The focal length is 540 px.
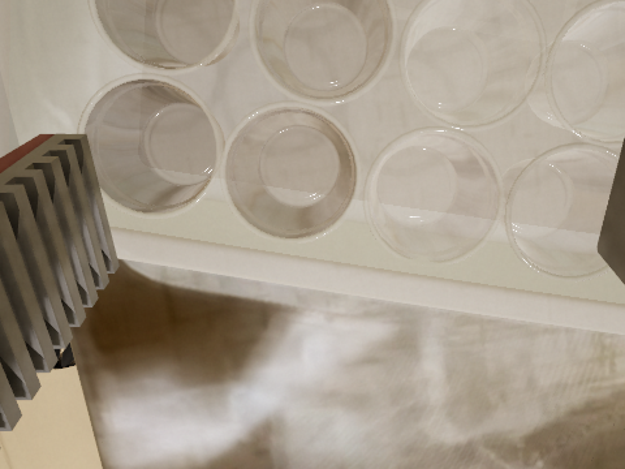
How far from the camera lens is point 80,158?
70 mm

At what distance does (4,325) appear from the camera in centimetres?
5.3

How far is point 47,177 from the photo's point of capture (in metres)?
0.063

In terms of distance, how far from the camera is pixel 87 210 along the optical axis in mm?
71

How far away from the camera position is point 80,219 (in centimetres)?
7.0

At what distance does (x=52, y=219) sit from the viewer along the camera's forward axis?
0.062m

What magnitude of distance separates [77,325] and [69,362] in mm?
964

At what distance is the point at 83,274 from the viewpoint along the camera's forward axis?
70 millimetres

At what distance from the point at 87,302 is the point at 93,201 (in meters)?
0.013

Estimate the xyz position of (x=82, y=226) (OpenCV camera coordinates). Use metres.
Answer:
(-0.029, -0.001, 0.070)

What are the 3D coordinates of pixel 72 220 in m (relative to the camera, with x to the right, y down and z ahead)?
(-0.029, -0.002, 0.067)

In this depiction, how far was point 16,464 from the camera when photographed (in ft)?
3.775
